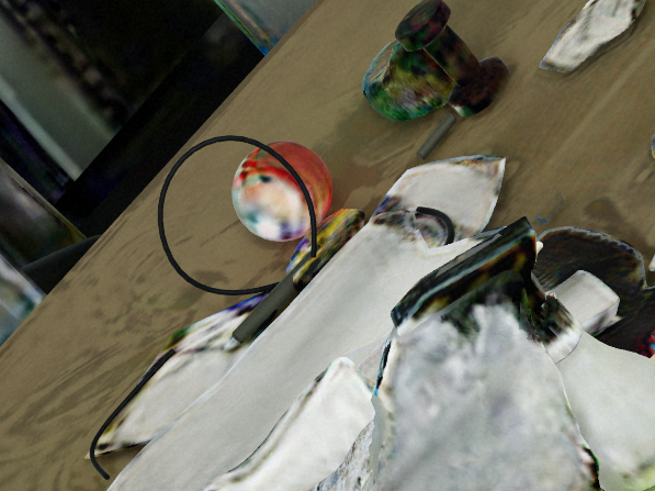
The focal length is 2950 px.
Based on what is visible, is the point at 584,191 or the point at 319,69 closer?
the point at 584,191

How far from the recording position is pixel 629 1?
1.989 m

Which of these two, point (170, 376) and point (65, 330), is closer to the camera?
point (170, 376)

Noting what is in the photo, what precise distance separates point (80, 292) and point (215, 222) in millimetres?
142

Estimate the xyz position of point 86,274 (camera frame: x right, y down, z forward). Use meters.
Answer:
(-0.188, 0.022, 2.297)

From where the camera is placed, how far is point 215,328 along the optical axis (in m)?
2.060

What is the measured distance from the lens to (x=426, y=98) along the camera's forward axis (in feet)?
6.788

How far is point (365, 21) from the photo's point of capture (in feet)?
7.477

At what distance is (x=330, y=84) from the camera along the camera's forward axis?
224.0cm

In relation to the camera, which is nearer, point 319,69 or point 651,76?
point 651,76

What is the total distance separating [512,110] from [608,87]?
0.298 feet

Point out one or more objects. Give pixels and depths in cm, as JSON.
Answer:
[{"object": "translucent plastic bag", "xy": [517, 460], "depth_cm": 138.5}, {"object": "dark reddish-brown cylinder", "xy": [493, 77], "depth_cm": 203.2}]

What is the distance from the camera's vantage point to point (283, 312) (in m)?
1.969

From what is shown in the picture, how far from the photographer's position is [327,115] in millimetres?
2203

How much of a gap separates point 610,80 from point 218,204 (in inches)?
15.55

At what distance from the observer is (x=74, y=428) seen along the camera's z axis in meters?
2.115

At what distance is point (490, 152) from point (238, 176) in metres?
0.191

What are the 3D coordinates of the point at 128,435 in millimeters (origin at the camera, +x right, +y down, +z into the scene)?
(-137, 131, 2030)
